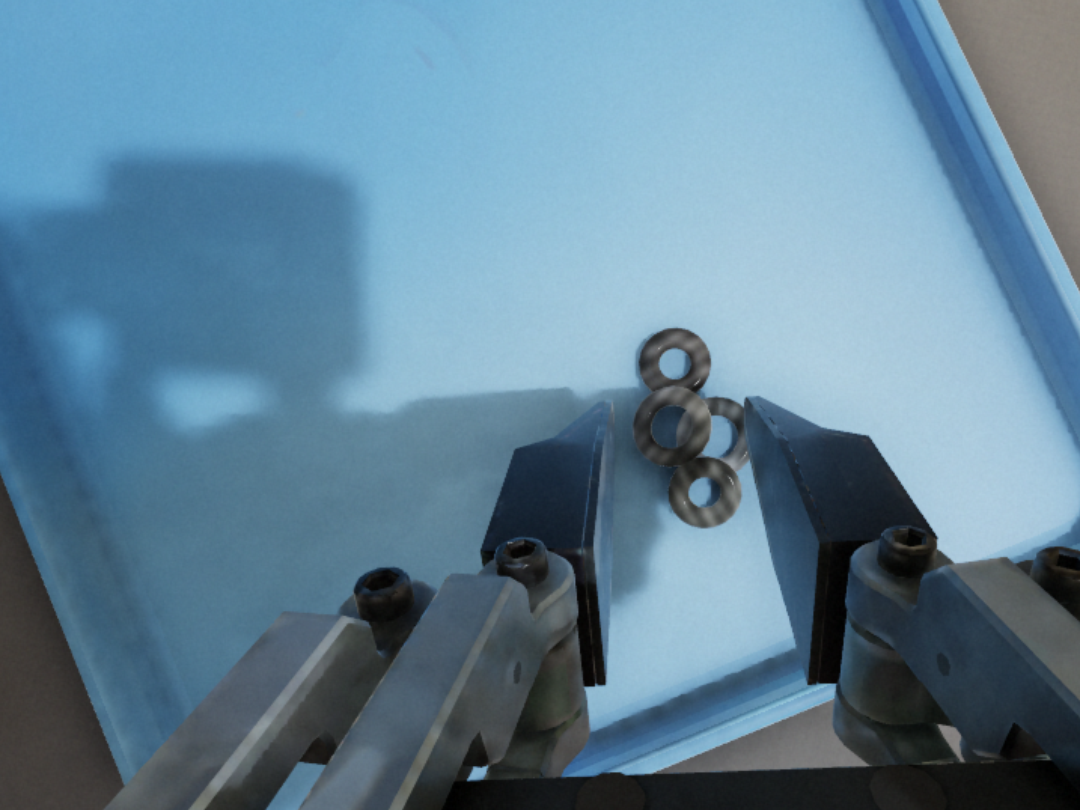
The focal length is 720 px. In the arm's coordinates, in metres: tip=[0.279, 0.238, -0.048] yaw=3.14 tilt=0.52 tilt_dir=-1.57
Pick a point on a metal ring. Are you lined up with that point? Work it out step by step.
Metal ring: pixel (646, 360)
Spot straight below the gripper: (676, 420)
Offset right in the image ≈ -0.006 m
Offset up in the image ≈ 0.012 m
Image right, in the arm's axes = (cos(yaw), sin(yaw)) = (cos(3.14), sin(3.14)) = (-1.000, 0.002)
Image up, in the arm's axes = (-sin(yaw), cos(yaw)) = (-0.002, -1.000)
Move = offset right × image right + offset up × image up = -0.006 × (-1.000, 0.002) + 0.012 × (-0.002, -1.000) = (0.006, -0.012) m
Goal = tip + move = (0.279, 0.238) + (0.006, -0.012) = (0.285, 0.226) m
Length of the move = √(0.006² + (-0.012)²) = 0.013 m
Lined up (within 0.02 m)? 0.013 < 0.02, so yes
